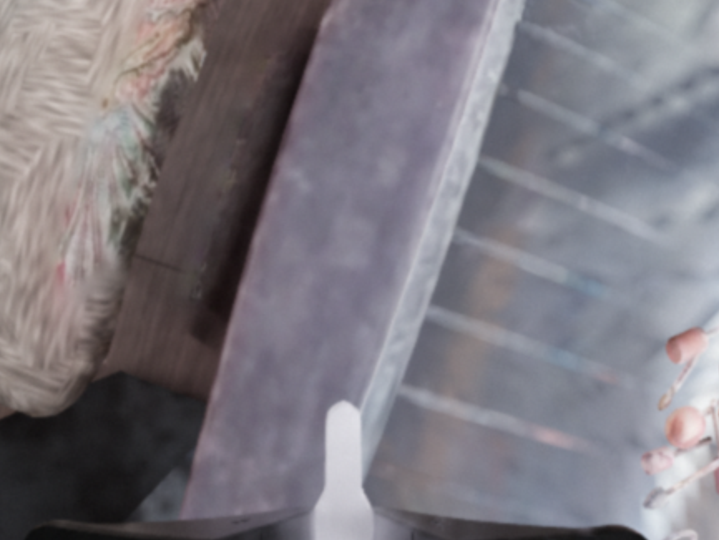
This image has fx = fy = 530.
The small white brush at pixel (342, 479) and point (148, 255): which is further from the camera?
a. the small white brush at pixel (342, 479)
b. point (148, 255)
b
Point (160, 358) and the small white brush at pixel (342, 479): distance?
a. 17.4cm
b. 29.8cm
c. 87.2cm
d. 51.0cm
d
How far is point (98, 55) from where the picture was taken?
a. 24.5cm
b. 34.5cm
a
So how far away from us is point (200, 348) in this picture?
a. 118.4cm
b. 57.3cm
b
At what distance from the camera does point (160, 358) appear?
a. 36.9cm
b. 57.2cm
b
